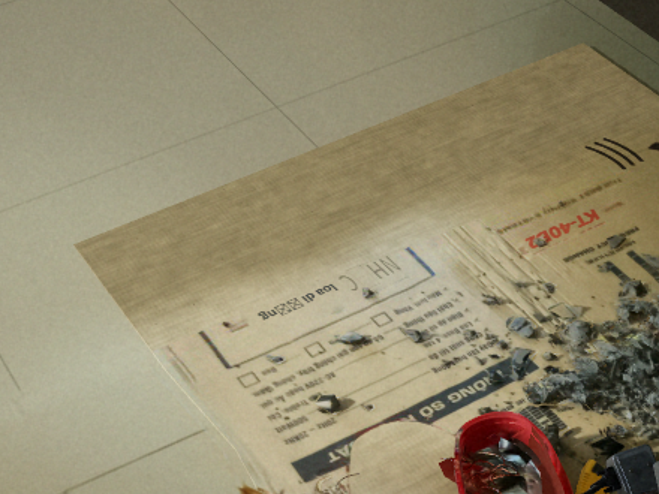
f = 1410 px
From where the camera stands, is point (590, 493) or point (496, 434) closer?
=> point (590, 493)
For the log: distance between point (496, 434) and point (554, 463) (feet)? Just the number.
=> 0.3
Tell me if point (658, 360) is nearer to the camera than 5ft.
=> No
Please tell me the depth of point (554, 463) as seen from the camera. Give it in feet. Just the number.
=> 5.5
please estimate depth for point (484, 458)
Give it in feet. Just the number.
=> 5.7
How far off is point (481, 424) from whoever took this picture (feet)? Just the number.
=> 5.7
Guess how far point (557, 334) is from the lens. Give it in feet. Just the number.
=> 6.5
